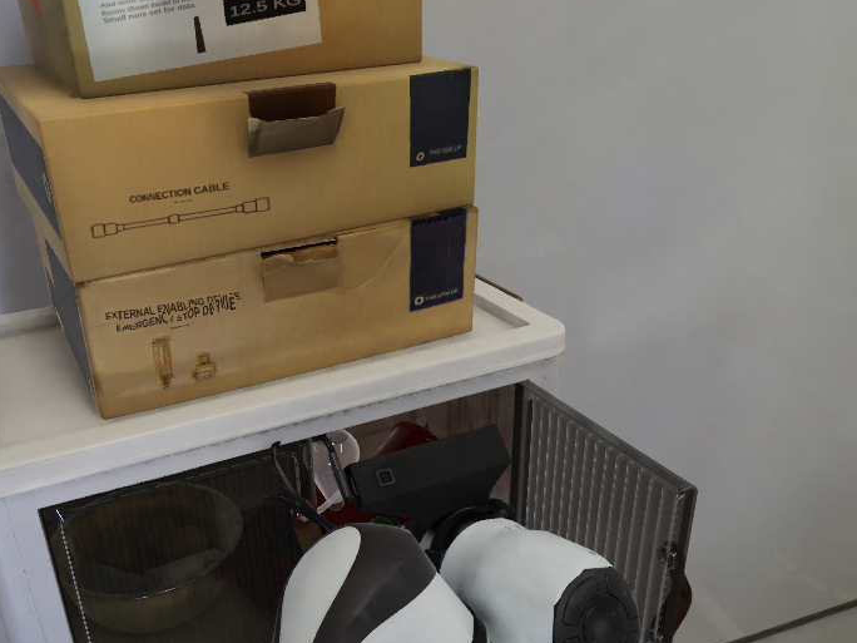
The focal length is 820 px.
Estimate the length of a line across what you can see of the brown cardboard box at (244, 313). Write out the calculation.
True span: about 33.1 cm
Opposite edges: (58, 319), (473, 306)
Span in pixels = sqrt((473 - 58)^2 + (319 - 306)^2) = 415 px
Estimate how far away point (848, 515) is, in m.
1.651
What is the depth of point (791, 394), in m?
1.447
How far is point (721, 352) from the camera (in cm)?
134.8
